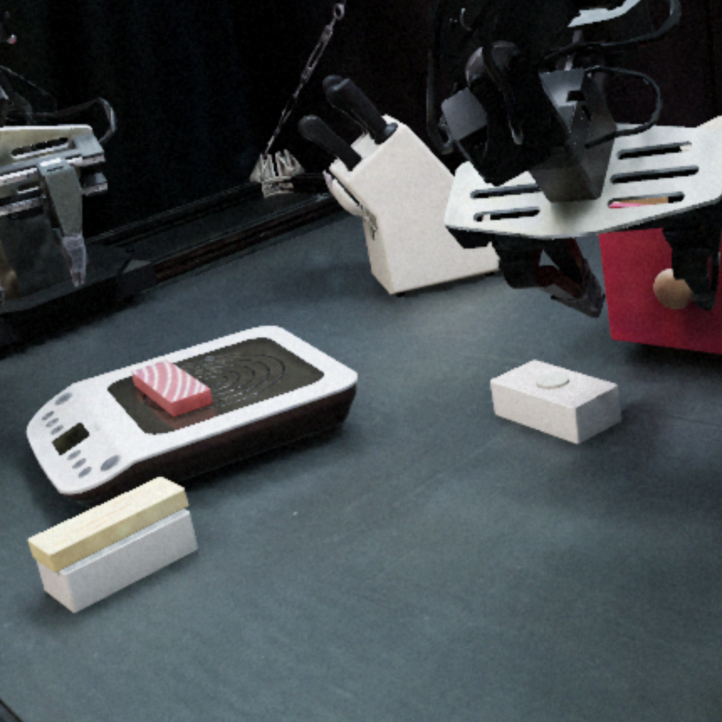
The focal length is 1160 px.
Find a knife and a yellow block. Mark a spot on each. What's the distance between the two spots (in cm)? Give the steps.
Knife: at (313, 131), depth ≈ 88.3 cm
Yellow block: at (62, 549), depth ≈ 54.6 cm
Gap across the image ≈ 25.9 cm
Depth gap = 88.3 - 54.6 = 33.7 cm
Distance = sqrt(gap across the image^2 + depth gap^2) = sqrt(25.9^2 + 33.7^2) = 42.5 cm
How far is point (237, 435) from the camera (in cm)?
65.1
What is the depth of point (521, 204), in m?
0.60
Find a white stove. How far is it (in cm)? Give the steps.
Location: (94, 457)
Edge pixels: (37, 460), (344, 365)
Size in pixels = sqrt((344 - 37)^2 + (460 - 365)^2) = 321 px
True size ≈ 18.8 cm
Depth = focal length * true size / size in pixels = 1160 * 18.8 / 321 = 67.9 cm
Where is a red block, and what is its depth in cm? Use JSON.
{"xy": [183, 390], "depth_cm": 68.4}
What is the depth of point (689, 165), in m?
0.56
